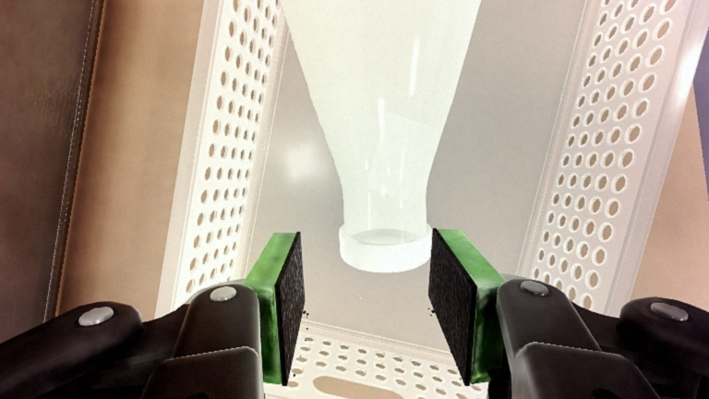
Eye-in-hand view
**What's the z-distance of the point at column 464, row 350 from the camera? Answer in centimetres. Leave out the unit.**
7.4

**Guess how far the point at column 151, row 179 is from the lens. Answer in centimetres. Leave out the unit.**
24.1

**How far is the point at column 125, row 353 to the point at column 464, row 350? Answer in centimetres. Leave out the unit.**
6.3

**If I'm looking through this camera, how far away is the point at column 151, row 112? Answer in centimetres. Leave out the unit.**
23.7

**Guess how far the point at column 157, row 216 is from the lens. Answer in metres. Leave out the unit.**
0.243

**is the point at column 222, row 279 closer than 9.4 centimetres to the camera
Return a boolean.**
false

